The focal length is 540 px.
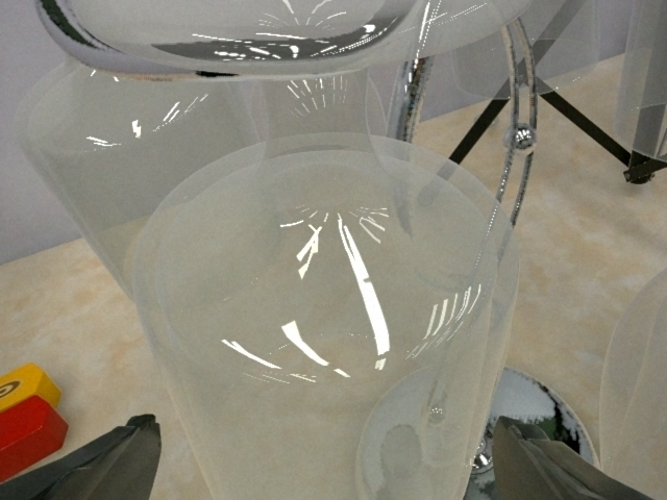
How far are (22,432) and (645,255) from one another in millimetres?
520

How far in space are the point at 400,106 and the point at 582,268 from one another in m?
0.369

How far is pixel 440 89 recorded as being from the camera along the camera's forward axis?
2.308 feet

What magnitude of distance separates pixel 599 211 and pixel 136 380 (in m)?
0.450

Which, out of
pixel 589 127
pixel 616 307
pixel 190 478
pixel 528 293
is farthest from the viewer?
pixel 589 127

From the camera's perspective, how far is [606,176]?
0.553 meters

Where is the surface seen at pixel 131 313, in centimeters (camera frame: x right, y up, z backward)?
(-19.7, -6.2, -53.3)

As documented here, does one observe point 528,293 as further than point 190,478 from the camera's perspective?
Yes

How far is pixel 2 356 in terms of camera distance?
1.708 feet

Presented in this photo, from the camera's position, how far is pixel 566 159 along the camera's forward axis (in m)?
0.586

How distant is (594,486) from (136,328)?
482mm

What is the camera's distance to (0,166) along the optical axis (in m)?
0.585

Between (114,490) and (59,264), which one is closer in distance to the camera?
(114,490)

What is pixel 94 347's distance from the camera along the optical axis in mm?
507

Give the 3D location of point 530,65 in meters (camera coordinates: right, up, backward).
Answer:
(0.076, 0.071, -0.210)

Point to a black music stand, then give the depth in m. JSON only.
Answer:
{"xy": [640, 165], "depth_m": 0.488}

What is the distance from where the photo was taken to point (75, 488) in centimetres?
9.7

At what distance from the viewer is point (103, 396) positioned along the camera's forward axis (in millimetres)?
460
